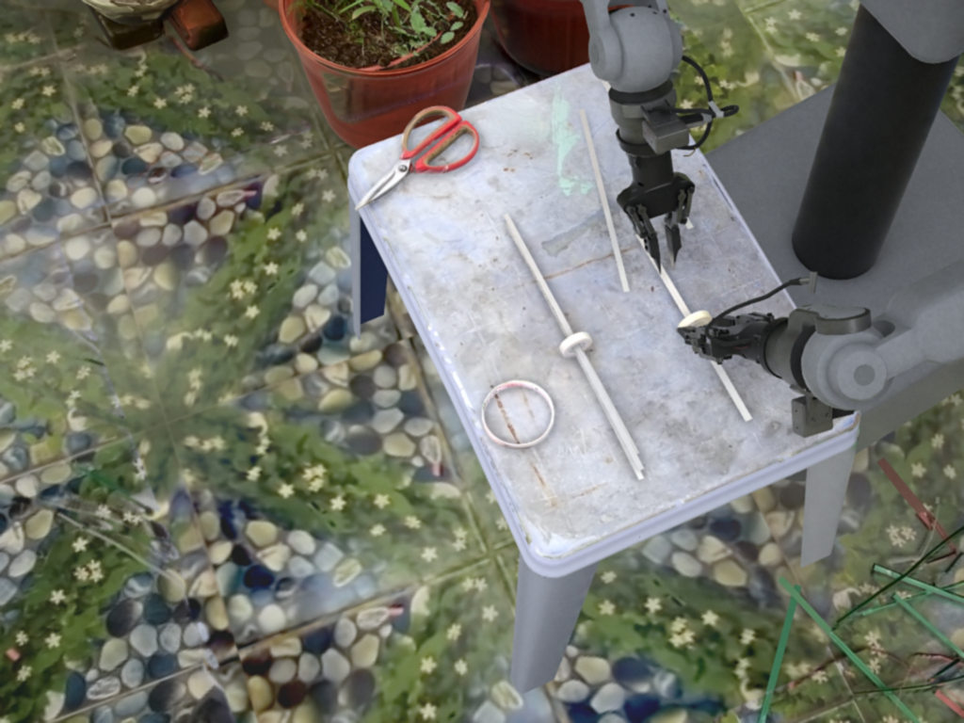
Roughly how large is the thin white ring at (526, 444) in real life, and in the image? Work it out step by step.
True span ≈ 9.0 cm
Edge pixels: (482, 415), (554, 415)
Span in the image = 554 - 482 = 72 px
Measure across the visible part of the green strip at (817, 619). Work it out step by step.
True span ≈ 21.7 cm
Edge pixels: (779, 578), (884, 689)
Span in the image = √((884 - 779)² + (689 - 578)²) = 153 px
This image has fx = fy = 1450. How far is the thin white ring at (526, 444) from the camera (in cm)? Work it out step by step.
Distance from the camera = focal length × true span / span in the image = 1450 × 9.0 / 72 = 181.2 cm
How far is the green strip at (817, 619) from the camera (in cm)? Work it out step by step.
Distance from the camera = focal length × true span / span in the image = 1450 × 21.7 / 153 = 205.7 cm
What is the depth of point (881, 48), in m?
1.666
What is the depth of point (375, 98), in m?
2.365
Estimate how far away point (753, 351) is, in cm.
164.6
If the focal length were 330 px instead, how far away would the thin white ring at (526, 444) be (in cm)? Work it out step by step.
Distance from the camera = focal length × true span / span in the image = 330 × 9.0 / 72 = 41.2 cm
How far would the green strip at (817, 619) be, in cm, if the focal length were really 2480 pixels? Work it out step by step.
Distance from the camera = focal length × true span / span in the image = 2480 × 21.7 / 153 = 351.7 cm
